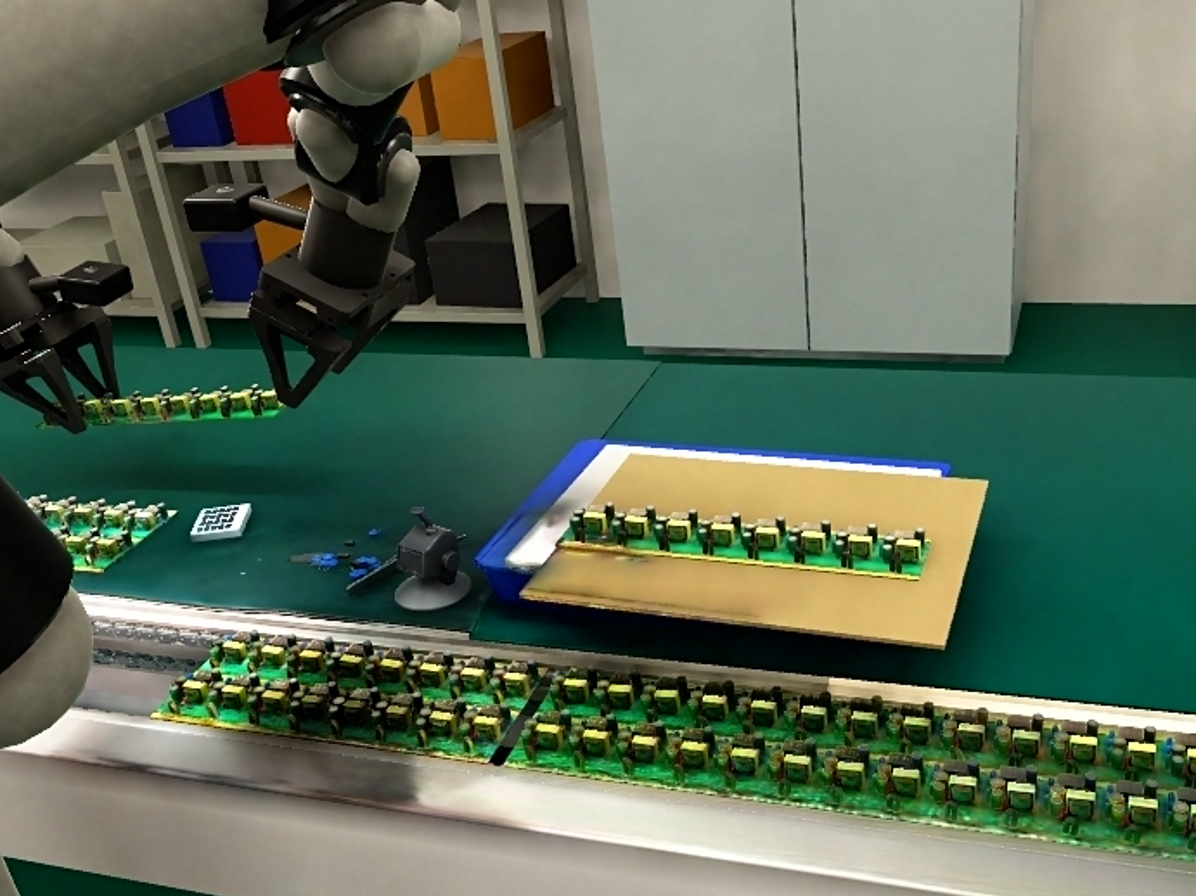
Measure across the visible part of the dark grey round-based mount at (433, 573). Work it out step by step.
Real size: about 5.9 cm
Endpoints: (432, 610), (436, 526)
Apparent size = sqrt((436 - 432)^2 + (610 - 526)^2) = 84 px
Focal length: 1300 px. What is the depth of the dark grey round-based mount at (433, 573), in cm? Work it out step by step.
Depth = focal length * real size / apparent size = 1300 * 5.9 / 84 = 91.3 cm
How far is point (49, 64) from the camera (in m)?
0.402
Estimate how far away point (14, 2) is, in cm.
39.6
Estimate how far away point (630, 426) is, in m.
1.163
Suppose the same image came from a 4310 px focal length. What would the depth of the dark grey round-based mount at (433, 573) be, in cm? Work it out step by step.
Depth = focal length * real size / apparent size = 4310 * 5.9 / 84 = 302.7 cm
